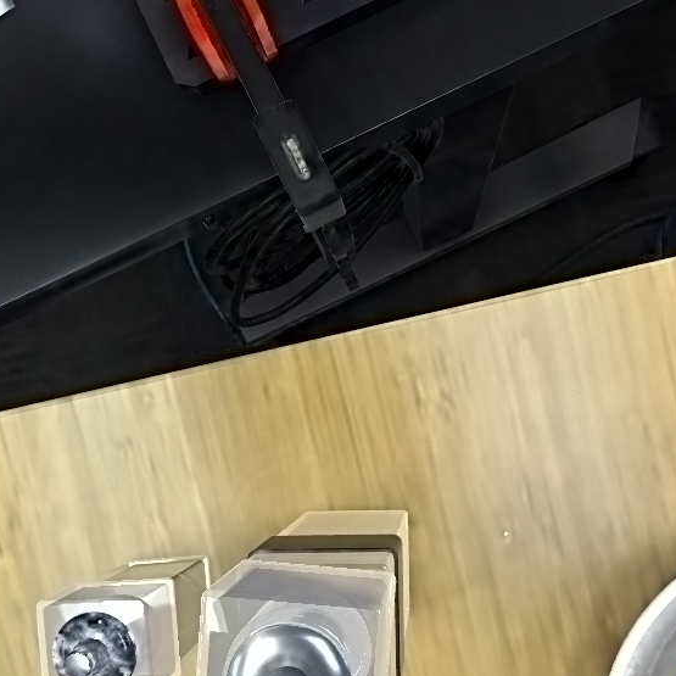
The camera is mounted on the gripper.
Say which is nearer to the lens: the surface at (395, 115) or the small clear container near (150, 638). Going with the small clear container near (150, 638).
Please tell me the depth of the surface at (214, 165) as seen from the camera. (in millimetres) Maybe 358mm.
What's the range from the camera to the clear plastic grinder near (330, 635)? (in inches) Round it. Roughly 7in from the viewpoint.
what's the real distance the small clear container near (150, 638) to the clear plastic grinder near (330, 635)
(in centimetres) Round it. Just about 11cm.
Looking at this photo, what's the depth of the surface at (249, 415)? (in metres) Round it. Maybe 0.35m.
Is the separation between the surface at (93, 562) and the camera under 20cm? No
